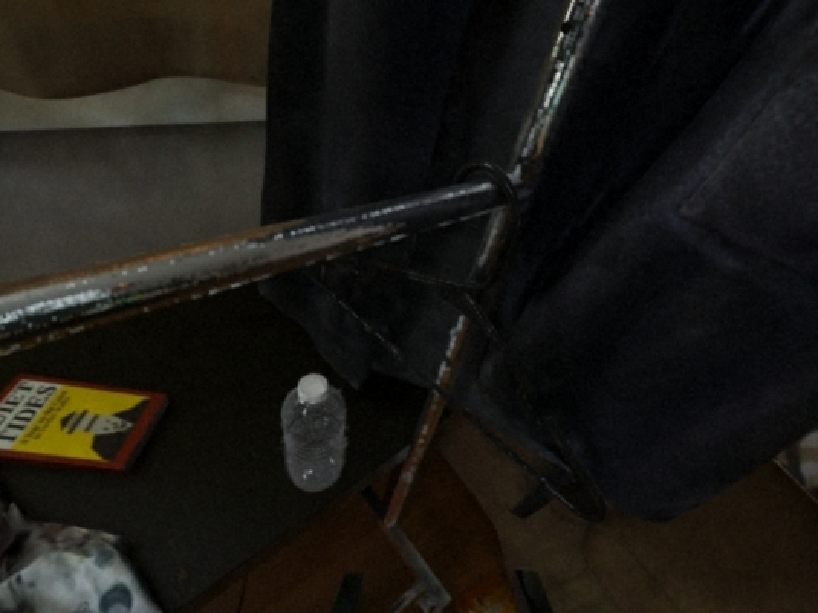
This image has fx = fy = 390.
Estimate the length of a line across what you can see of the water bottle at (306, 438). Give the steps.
Real span ≈ 6.9 cm
Endpoints: (283, 440), (346, 437)
Span in pixels = √((346 − 283)² + (440 − 437)²) = 63 px
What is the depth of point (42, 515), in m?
0.420
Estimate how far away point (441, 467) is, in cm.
104.1
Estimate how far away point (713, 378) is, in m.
0.260
